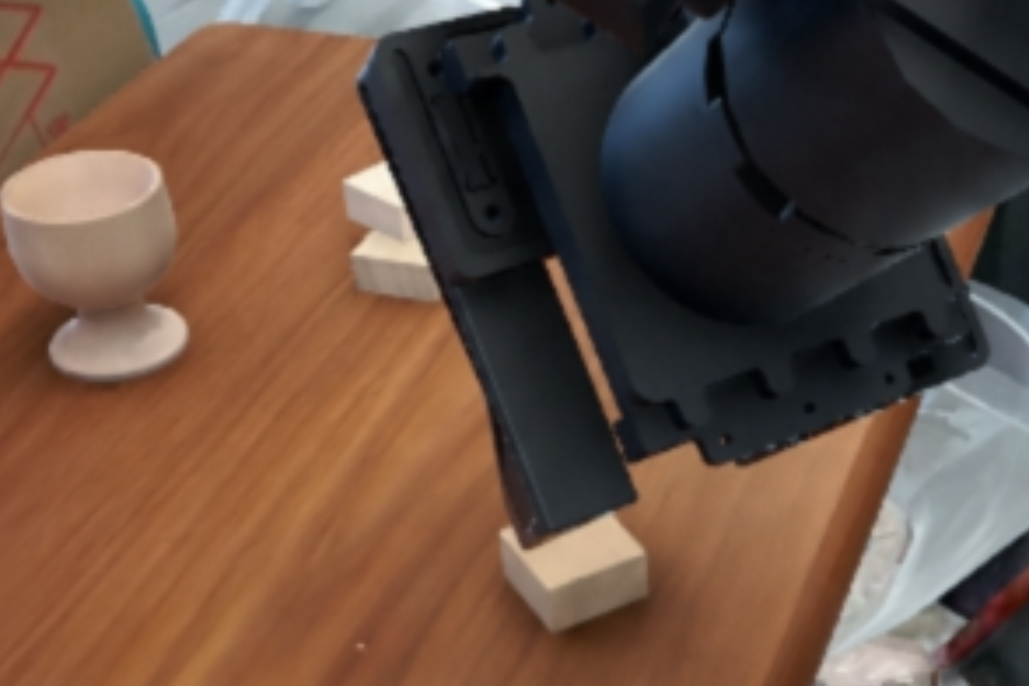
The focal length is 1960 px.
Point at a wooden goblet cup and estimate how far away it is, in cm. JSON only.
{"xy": [110, 204], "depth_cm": 60.3}
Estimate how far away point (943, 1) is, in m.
0.28
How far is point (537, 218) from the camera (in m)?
0.39
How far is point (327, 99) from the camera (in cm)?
76.0
